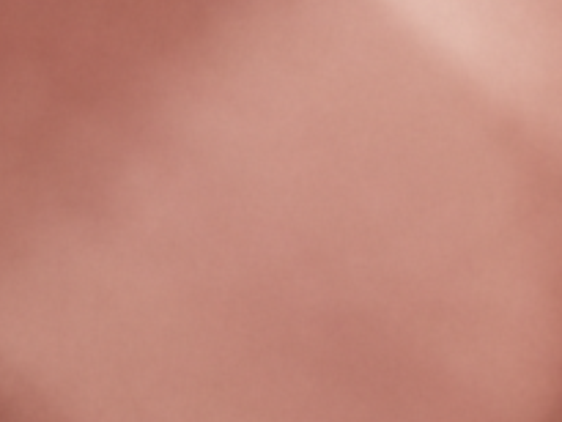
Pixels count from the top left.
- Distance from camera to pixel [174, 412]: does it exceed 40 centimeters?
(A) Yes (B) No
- (B)
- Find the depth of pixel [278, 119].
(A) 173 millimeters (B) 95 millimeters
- (A)
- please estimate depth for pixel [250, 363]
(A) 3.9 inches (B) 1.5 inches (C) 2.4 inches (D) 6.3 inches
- (D)
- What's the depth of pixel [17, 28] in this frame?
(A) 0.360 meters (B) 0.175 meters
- (B)
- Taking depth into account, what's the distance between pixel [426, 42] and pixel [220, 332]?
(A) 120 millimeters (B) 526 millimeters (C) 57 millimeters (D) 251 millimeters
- (C)
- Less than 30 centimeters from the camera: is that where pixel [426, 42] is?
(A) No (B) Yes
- (B)
